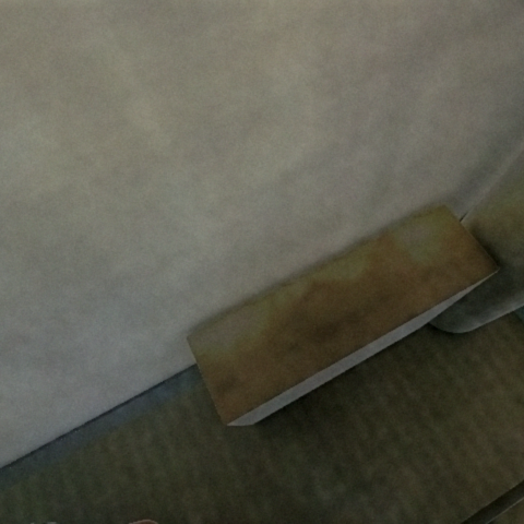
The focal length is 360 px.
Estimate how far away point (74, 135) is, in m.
0.11
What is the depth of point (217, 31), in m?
0.11
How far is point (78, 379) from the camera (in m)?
0.28
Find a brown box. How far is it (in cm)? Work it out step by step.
Position in the image: (342, 319)
Edges: (207, 386), (481, 245)
Size in pixels = sqrt((481 - 207)^2 + (386 - 245)^2) = 308 px
Physical size: about 27.4 cm
Depth = focal length * physical size / size in pixels = 360 * 27.4 / 308 = 32.0 cm
